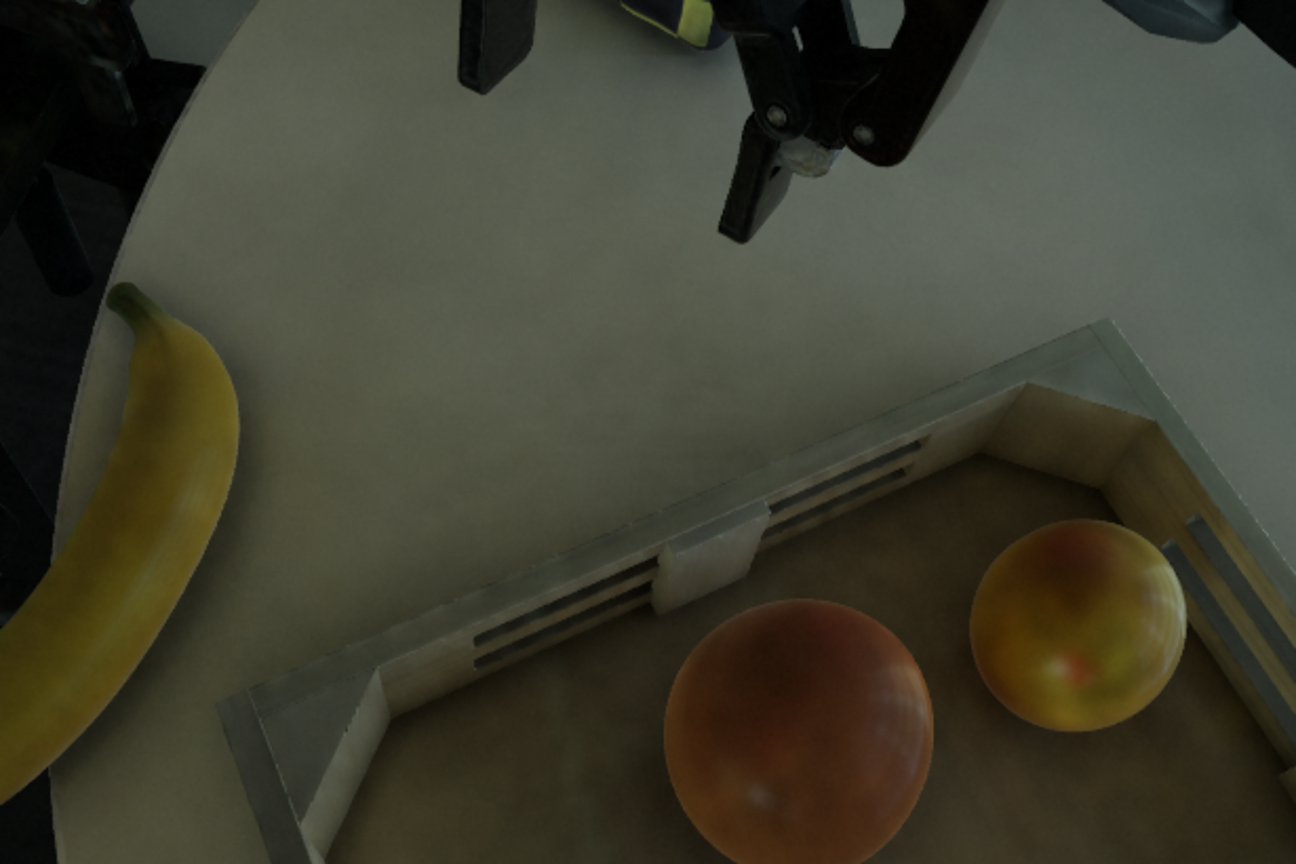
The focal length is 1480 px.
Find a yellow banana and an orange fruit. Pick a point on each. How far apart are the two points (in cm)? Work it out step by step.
Yellow banana: at (26, 700), depth: about 38.1 cm
Orange fruit: at (839, 740), depth: about 35.6 cm
Gap across the image: about 20.7 cm
Depth gap = 38.1 - 35.6 = 2.5 cm
Total distance = sqrt(gap across the image^2 + depth gap^2) = sqrt(20.7^2 + 2.5^2) = 20.9 cm
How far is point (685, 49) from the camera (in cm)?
56.7
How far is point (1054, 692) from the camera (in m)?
0.401
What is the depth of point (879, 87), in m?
0.273
